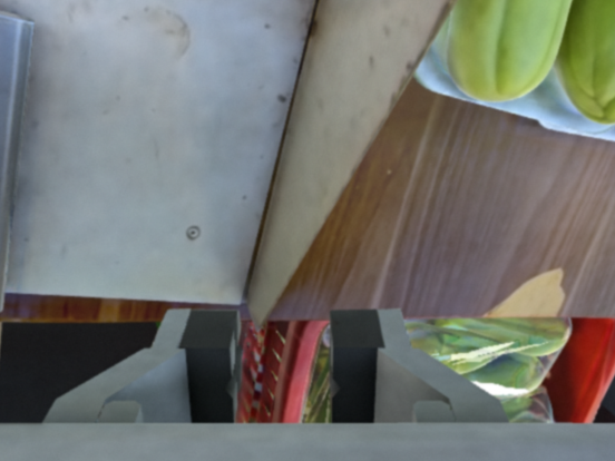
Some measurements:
- I'm checking: pixel column 134, row 27 further than 60 cm from the camera?
Options: No | Yes
- No
- Can you estimate how far pixel column 134, row 27 is from pixel column 318, row 186?
Options: 25 cm | 5 cm | 12 cm
- 12 cm
- Would pixel column 459, row 447 be more than 10 cm from the camera in this shot?
Options: Yes | No
- No
- When you look at this picture and think about how far things are from the camera, which would you say is nearer, pixel column 343, row 362 or pixel column 330, row 98?
Options: pixel column 343, row 362 | pixel column 330, row 98
- pixel column 343, row 362
